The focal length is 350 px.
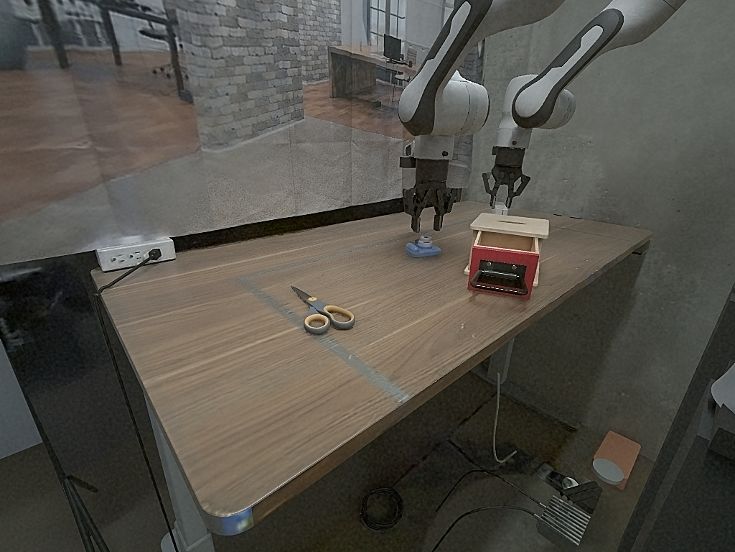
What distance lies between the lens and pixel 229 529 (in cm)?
28.5

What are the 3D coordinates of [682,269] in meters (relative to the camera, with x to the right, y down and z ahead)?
(1.050, -0.023, 1.183)

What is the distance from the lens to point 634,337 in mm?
1330

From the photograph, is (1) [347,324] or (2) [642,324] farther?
(2) [642,324]

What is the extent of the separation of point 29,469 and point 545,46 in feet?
8.022

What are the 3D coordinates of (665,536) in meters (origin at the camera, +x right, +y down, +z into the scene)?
(0.350, 0.306, 0.416)

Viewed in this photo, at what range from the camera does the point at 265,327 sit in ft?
1.801

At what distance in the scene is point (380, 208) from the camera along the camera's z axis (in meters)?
1.355

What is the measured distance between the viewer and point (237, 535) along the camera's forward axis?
42.71 inches

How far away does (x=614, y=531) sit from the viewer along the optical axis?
3.693 ft

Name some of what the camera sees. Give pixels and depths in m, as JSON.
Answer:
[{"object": "wooden box", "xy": [512, 228], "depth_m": 0.722}, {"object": "white power outlet box", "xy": [113, 263], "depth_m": 0.740}, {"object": "scissors", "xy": [321, 315], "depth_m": 0.566}, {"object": "drawer", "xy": [492, 267], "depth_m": 0.659}]

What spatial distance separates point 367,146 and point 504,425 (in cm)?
127.5

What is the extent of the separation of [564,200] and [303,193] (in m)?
1.036

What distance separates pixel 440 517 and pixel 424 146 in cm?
113.8

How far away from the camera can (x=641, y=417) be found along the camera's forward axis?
54.12 inches

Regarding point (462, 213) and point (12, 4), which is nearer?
point (12, 4)

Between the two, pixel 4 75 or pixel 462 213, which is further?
pixel 462 213

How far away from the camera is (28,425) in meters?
1.343
